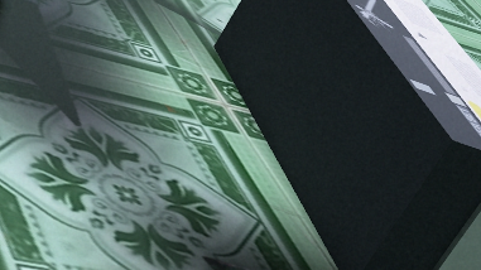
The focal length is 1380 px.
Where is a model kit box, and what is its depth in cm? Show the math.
Location: (356, 101)
Endpoints: (277, 161), (421, 46)
Span in pixels = √((421 − 277)² + (161 − 46)²) = 184 px
Actual span ≈ 13.5 cm
Distance = focal length × actual span / span in pixels = 1380 × 13.5 / 184 = 101.2 cm
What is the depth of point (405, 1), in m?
1.082
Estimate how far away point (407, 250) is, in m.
0.900
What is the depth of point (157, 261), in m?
0.826
